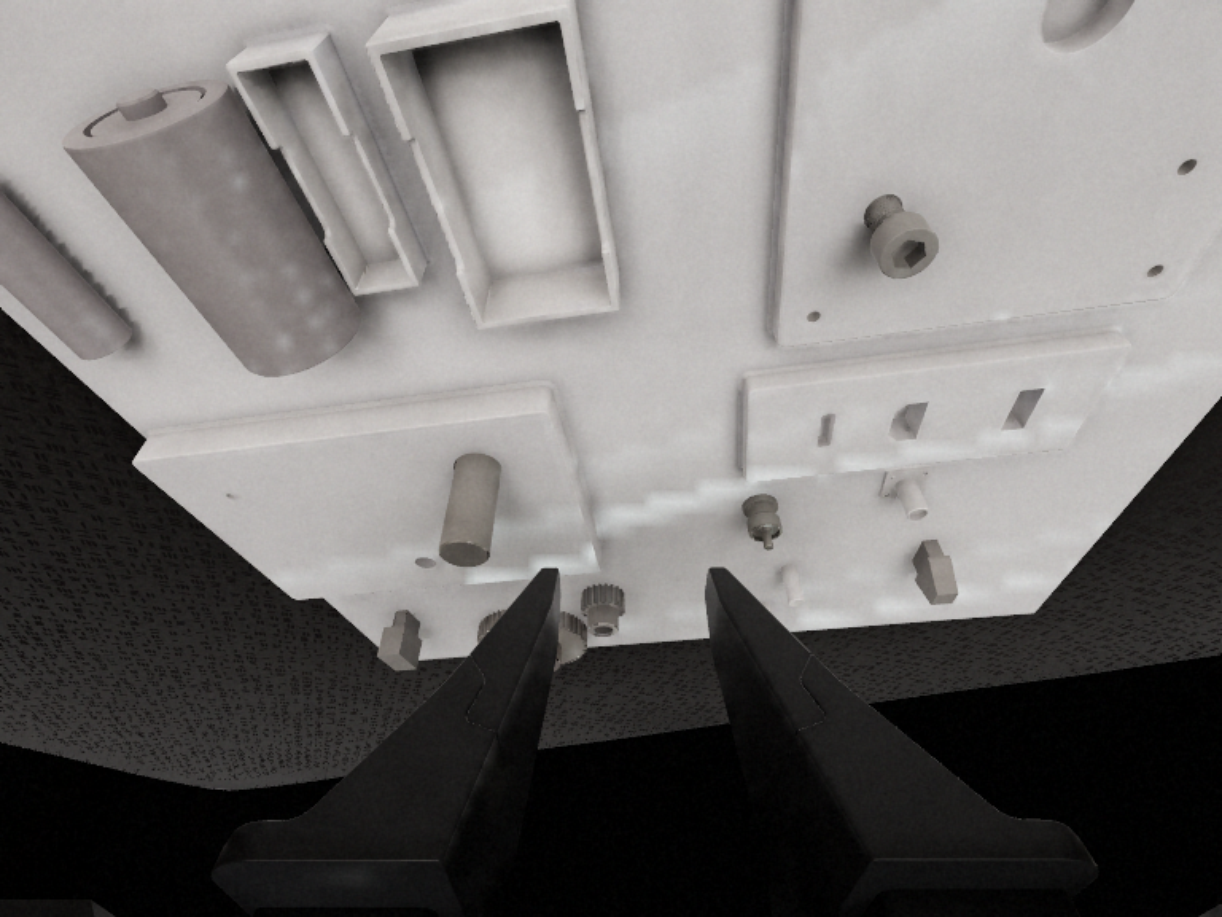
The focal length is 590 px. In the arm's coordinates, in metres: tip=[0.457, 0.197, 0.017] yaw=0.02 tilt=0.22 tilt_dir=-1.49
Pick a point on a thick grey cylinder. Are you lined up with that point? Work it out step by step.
Thick grey cylinder: at (179, 147)
Going straight down, the gripper lands at: (623, 361)
Error right in the picture ≈ -0.087 m
Error up in the picture ≈ 0.079 m
Picture right, in the arm's axes = (cos(yaw), sin(yaw)) = (cos(0.02), sin(0.02)) = (1.000, 0.020)
Picture up, in the arm's axes = (-sin(yaw), cos(yaw)) = (-0.020, 1.000)
Move = error right * picture right + error up * picture up = -0.087 * (1.000, 0.020) + 0.079 * (-0.020, 1.000) = (-0.089, 0.077) m
Goal = tip + move = (0.457, 0.197) + (-0.089, 0.077) = (0.368, 0.274) m
Length of the move = sqrt((-0.089)^2 + 0.077^2) = 0.118 m
Lined up (within 0.02 m)? 0.118 >= 0.02, so no
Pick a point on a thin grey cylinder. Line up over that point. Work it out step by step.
Thin grey cylinder: at (46, 288)
Going straight down, the gripper lands at: (623, 361)
Error right in the picture ≈ -0.152 m
Error up in the picture ≈ 0.037 m
Picture right, in the arm's axes = (cos(yaw), sin(yaw)) = (cos(0.02), sin(0.02)) = (1.000, 0.020)
Picture up, in the arm's axes = (-sin(yaw), cos(yaw)) = (-0.020, 1.000)
Move = error right * picture right + error up * picture up = -0.152 * (1.000, 0.020) + 0.037 * (-0.020, 1.000) = (-0.153, 0.034) m
Goal = tip + move = (0.457, 0.197) + (-0.153, 0.034) = (0.304, 0.231) m
Length of the move = sqrt((-0.153)^2 + 0.034^2) = 0.157 m
Lined up already (within 0.02 m)? 0.157 >= 0.02, so no
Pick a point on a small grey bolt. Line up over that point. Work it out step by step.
Small grey bolt: at (896, 252)
Going straight down, the gripper lands at: (623, 361)
Error right in the picture ≈ 0.062 m
Error up in the picture ≈ 0.052 m
Picture right, in the arm's axes = (cos(yaw), sin(yaw)) = (cos(0.02), sin(0.02)) = (1.000, 0.020)
Picture up, in the arm's axes = (-sin(yaw), cos(yaw)) = (-0.020, 1.000)
Move = error right * picture right + error up * picture up = 0.062 * (1.000, 0.020) + 0.052 * (-0.020, 1.000) = (0.061, 0.053) m
Goal = tip + move = (0.457, 0.197) + (0.061, 0.053) = (0.518, 0.250) m
Length of the move = sqrt(0.061^2 + 0.053^2) = 0.081 m
Lined up already (within 0.02 m)? 0.081 >= 0.02, so no
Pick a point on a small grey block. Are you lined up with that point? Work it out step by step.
Small grey block: at (398, 645)
Going straight down, the gripper lands at: (623, 361)
Error right in the picture ≈ -0.114 m
Error up in the picture ≈ -0.171 m
Picture right, in the arm's axes = (cos(yaw), sin(yaw)) = (cos(0.02), sin(0.02)) = (1.000, 0.020)
Picture up, in the arm's axes = (-sin(yaw), cos(yaw)) = (-0.020, 1.000)
Move = error right * picture right + error up * picture up = -0.114 * (1.000, 0.020) + (-0.171) * (-0.020, 1.000) = (-0.111, -0.173) m
Goal = tip + move = (0.457, 0.197) + (-0.111, -0.173) = (0.346, 0.024) m
Length of the move = sqrt((-0.111)^2 + (-0.173)^2) = 0.206 m
Lined up (within 0.02 m)? 0.206 >= 0.02, so no
